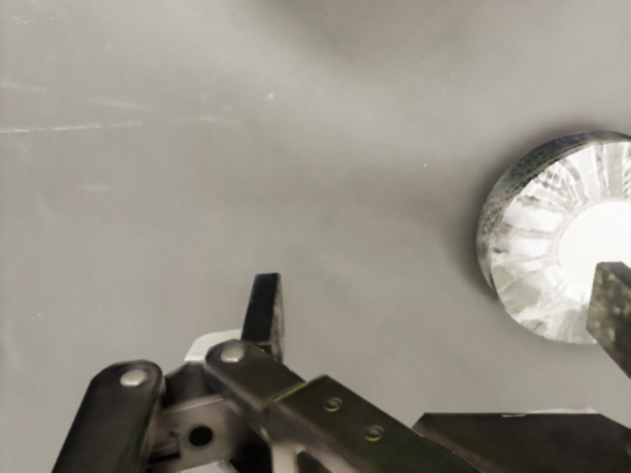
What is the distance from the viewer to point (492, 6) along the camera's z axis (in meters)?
0.17

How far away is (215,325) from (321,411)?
0.13 metres

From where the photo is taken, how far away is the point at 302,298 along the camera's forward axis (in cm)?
20.7

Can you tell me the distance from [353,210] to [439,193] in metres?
0.03

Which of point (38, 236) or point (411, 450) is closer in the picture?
point (411, 450)

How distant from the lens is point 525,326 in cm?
19.0

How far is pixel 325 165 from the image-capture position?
0.19m

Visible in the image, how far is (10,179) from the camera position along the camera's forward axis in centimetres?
19.1

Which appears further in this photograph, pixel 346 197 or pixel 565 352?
pixel 565 352

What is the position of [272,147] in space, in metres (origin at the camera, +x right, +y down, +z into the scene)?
(-0.014, -0.030, 0.187)

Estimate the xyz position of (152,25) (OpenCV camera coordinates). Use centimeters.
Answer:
(-5.1, -6.5, 17.3)

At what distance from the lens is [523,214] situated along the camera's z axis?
0.573ft

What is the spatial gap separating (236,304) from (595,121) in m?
0.14

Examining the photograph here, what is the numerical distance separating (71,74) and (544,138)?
0.16 meters

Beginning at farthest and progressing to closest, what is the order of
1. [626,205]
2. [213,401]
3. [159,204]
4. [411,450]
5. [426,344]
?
1. [426,344]
2. [159,204]
3. [626,205]
4. [213,401]
5. [411,450]

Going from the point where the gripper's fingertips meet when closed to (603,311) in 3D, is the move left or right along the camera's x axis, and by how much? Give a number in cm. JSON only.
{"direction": "right", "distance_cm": 4.2}

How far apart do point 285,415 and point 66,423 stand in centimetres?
17.6

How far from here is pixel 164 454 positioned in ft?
0.35

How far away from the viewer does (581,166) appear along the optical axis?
0.554 ft

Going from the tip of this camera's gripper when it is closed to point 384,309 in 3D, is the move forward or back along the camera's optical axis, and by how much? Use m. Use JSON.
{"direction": "forward", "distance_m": 0.040}

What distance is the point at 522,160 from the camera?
0.18m

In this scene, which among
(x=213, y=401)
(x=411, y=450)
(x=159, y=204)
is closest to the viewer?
(x=411, y=450)

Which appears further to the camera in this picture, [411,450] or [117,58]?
[117,58]

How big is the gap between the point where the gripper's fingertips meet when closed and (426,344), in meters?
0.06

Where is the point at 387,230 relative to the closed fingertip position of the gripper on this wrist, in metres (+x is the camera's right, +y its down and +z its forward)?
(-0.008, -0.015, 0.028)

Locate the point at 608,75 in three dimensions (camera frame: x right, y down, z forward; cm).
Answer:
(9.4, -5.2, 17.9)

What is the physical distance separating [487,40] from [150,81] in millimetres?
107
